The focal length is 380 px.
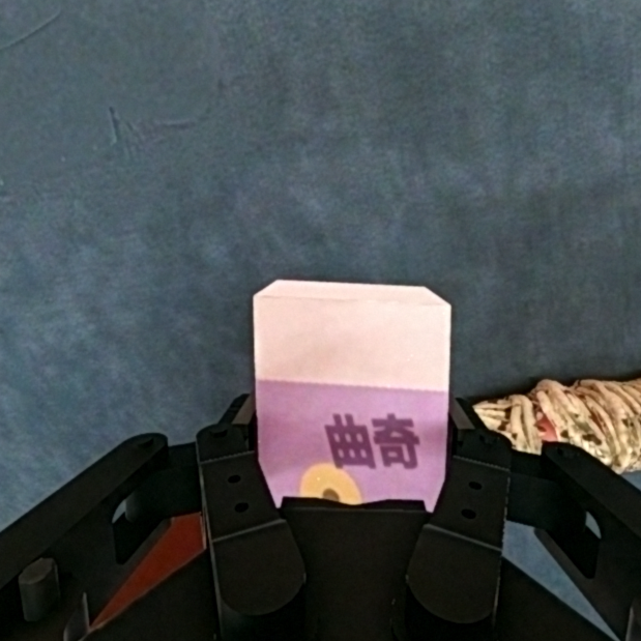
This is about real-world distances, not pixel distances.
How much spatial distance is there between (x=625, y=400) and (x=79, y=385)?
0.983ft

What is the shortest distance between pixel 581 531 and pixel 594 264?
0.523ft

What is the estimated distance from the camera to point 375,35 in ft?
0.60

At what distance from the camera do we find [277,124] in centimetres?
19.8

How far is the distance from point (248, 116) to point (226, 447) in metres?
0.17

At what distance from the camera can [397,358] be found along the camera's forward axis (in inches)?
4.55

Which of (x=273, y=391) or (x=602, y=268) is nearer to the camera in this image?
(x=273, y=391)

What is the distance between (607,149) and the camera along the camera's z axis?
18.8 cm

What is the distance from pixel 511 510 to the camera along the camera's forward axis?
0.333 ft

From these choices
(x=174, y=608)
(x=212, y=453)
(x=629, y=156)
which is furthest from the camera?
(x=629, y=156)

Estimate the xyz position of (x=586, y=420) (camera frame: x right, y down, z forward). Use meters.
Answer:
(0.127, 0.046, 0.180)

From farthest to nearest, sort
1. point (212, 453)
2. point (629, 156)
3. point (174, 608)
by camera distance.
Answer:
point (629, 156), point (212, 453), point (174, 608)

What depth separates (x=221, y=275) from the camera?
21.9 centimetres

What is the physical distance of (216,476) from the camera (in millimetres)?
84

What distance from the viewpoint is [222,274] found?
8.60 inches

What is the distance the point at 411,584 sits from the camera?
0.06 m

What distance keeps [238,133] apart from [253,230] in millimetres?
51

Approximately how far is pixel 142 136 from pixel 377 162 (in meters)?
0.13

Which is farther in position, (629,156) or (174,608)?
(629,156)

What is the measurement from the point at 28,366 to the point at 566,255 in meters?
0.32

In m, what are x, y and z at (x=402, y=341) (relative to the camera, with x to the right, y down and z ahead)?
(0.025, 0.005, 0.114)

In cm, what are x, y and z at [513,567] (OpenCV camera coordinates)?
(3.3, 4.2, 6.8)

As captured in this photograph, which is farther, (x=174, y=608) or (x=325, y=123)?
(x=325, y=123)
